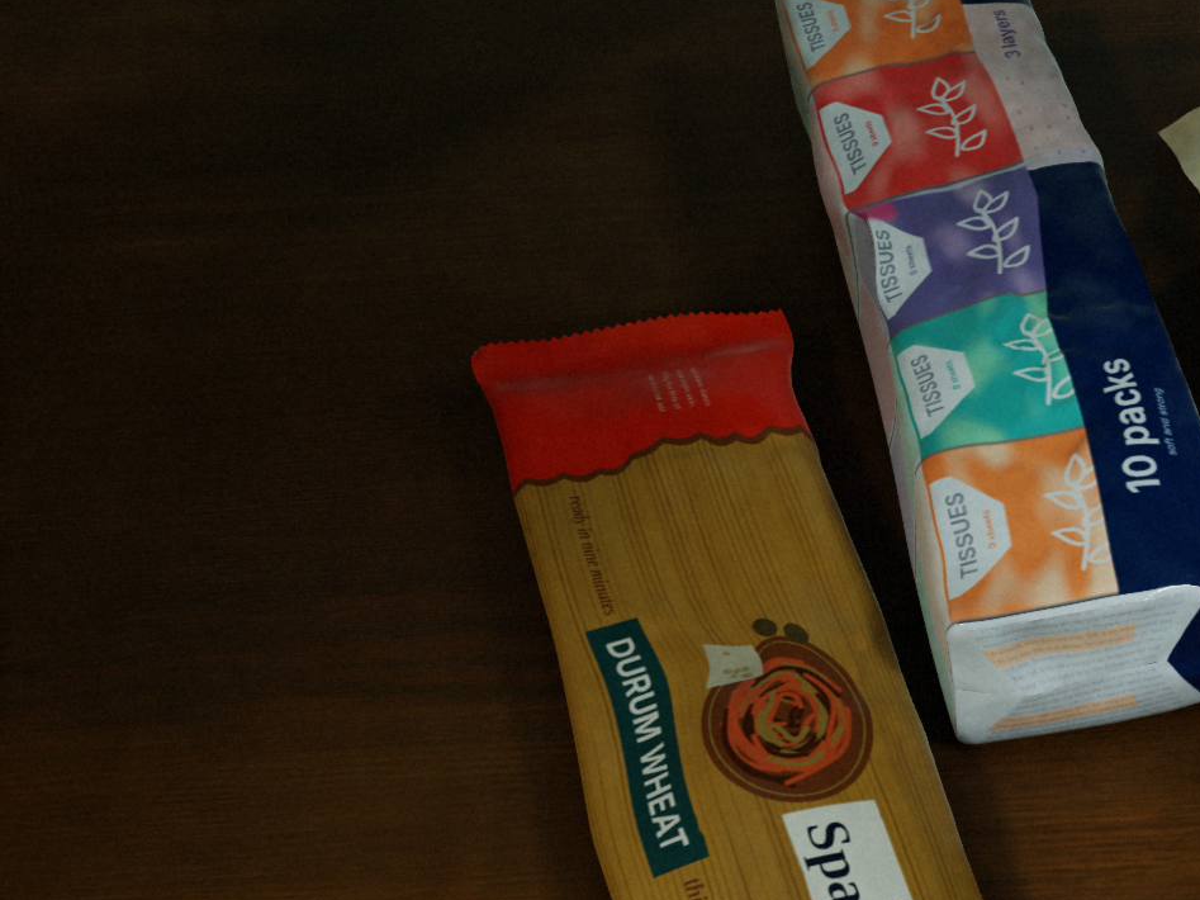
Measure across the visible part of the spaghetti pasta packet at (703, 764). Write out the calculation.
Real size ≈ 8.1 cm
Edges: (586, 807), (908, 690)
Apparent size = √((908 − 586)² + (807 − 690)²) = 343 px
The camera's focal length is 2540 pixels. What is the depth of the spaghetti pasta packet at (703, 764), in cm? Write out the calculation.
Distance = focal length × real size / apparent size = 2540 × 8.1 / 343 = 60.0 cm
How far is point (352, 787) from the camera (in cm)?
61.8
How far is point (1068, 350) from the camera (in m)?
0.634
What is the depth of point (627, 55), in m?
0.844
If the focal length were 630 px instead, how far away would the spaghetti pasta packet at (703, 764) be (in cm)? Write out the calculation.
Distance = focal length × real size / apparent size = 630 × 8.1 / 343 = 14.9 cm
